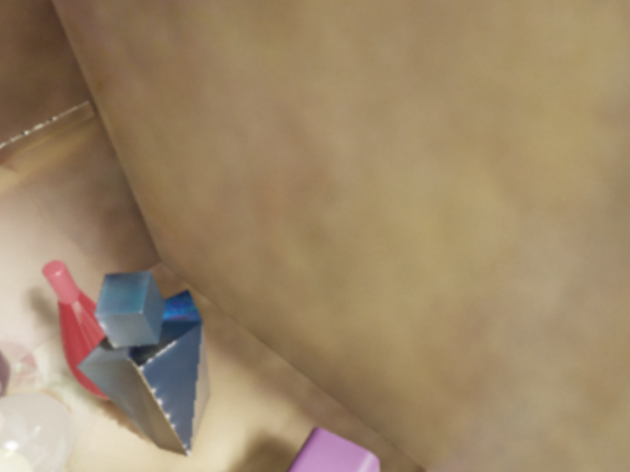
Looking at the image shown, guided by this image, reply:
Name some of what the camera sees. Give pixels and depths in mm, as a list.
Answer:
- faceted perfume bottle (165, 411): 414 mm

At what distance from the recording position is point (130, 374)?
1.298ft

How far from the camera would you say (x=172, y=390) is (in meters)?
0.407

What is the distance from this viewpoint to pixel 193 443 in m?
0.467

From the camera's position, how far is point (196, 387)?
42.7 centimetres

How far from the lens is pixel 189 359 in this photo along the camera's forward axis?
1.324 feet

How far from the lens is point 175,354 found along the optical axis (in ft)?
1.282

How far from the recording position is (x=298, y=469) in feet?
1.175
